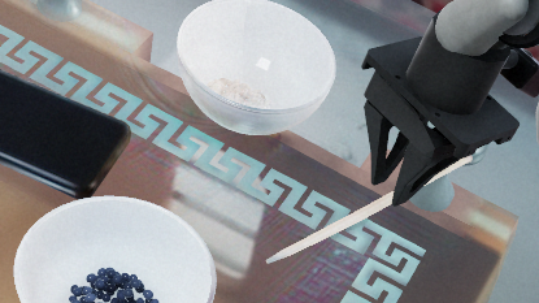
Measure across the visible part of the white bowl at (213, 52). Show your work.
Real span ≈ 11.9 cm
Edges: (179, 67), (336, 67)
Span in the image = 336 − 179 = 157 px
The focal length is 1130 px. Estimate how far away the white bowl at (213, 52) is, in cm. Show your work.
Depth = focal length × real span / span in the image = 1130 × 11.9 / 157 = 85.6 cm
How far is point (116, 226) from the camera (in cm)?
73.3
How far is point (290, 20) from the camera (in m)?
0.88
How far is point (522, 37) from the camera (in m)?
0.69
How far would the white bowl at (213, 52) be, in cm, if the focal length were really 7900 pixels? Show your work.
Depth = focal length × real span / span in the image = 7900 × 11.9 / 157 = 598.8 cm
